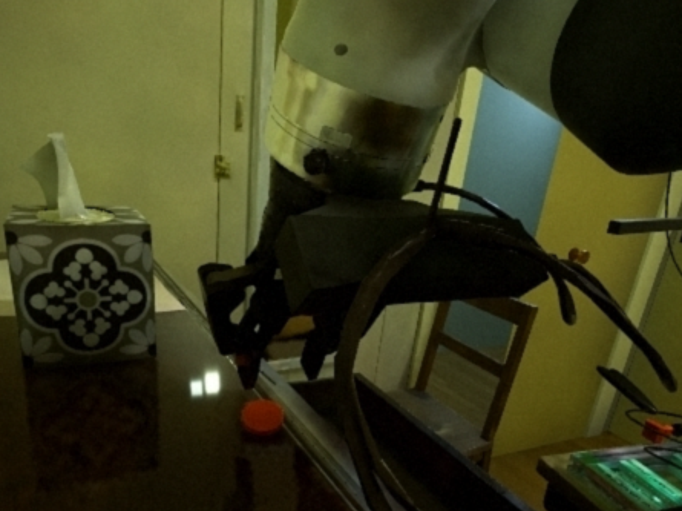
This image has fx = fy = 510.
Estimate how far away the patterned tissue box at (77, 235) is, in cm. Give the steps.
Actual size ≈ 17.5 cm
Edges: (71, 167), (90, 363)
Apparent size = √((90 − 71)² + (363 − 167)²) = 197 px
Depth = focal length × actual size ÷ apparent size = 510 × 17.5 ÷ 197 = 45.3 cm
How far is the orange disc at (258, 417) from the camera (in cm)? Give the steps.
Actual size ≈ 3.1 cm
Edges: (242, 417), (283, 417)
Apparent size = 283 − 242 = 41 px
Depth = focal length × actual size ÷ apparent size = 510 × 3.1 ÷ 41 = 38.6 cm
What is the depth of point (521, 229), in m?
0.265
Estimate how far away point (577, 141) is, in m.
1.834
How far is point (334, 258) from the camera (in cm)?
20.7
